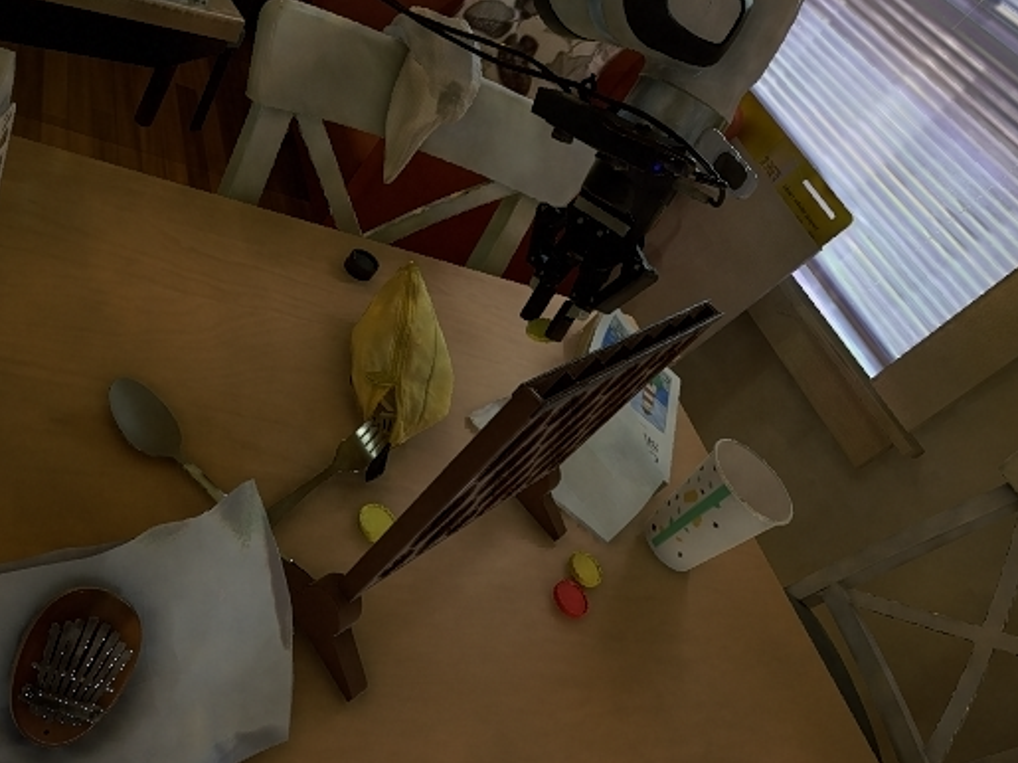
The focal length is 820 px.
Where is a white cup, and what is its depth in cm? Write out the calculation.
Pixel: (678, 528)
Edges: (668, 566), (768, 466)
Size in pixels = √((768 − 668)² + (566 − 466)²) = 141 px
Real size ≈ 13.1 cm
Distance from the camera = focal length × real size ÷ size in pixels = 820 × 13.1 ÷ 141 = 76.2 cm
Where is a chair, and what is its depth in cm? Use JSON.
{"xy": [912, 542], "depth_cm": 126.4}
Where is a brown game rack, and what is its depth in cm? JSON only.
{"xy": [505, 443], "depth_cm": 40.2}
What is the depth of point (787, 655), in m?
0.780
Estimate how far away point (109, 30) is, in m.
0.869
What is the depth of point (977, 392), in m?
1.388
